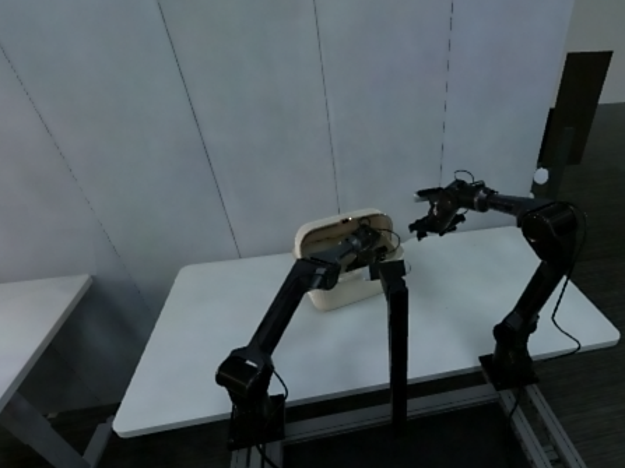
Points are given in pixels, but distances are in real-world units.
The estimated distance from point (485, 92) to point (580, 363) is 1.5 meters.
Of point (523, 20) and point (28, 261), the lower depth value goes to point (523, 20).
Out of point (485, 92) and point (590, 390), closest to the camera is point (485, 92).
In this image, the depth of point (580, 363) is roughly 1.6 meters.
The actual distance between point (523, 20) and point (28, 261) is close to 1.9 meters.
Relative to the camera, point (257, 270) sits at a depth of 1.5 meters.
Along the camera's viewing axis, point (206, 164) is 1.4 meters out.
